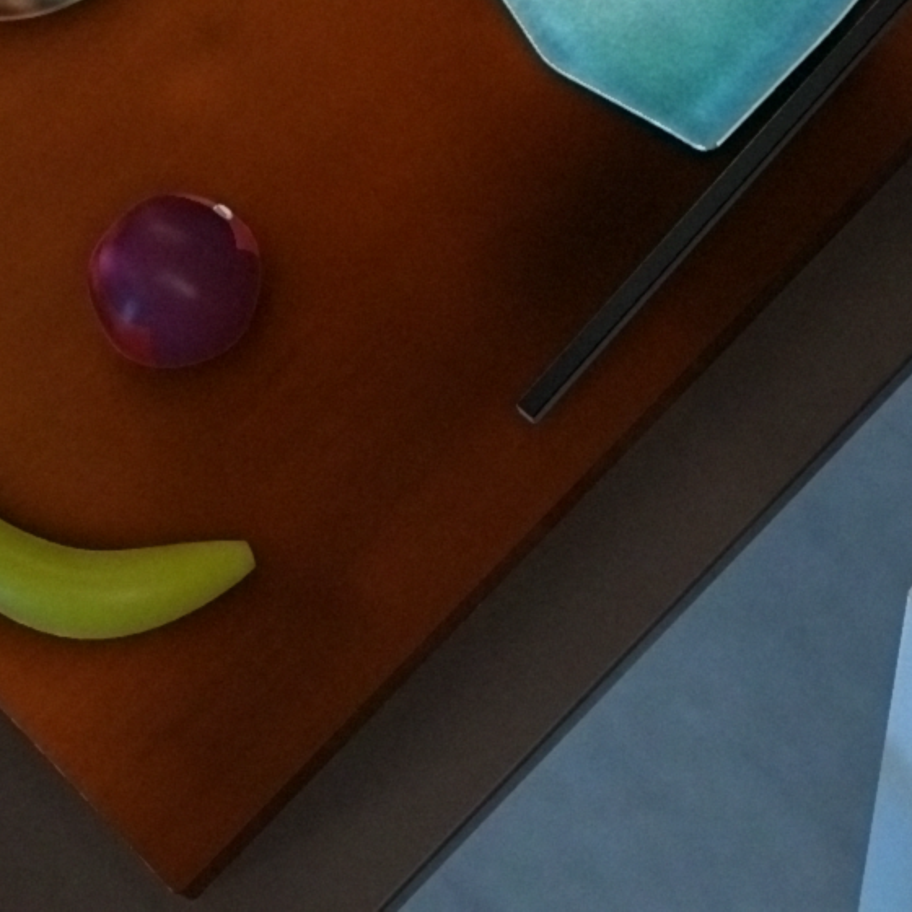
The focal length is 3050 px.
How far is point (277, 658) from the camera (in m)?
0.764
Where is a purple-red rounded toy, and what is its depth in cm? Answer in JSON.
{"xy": [184, 295], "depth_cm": 75.6}
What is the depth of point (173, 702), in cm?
76.2
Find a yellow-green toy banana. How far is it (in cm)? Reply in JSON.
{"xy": [26, 585], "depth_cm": 75.1}
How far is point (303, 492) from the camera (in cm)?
77.6
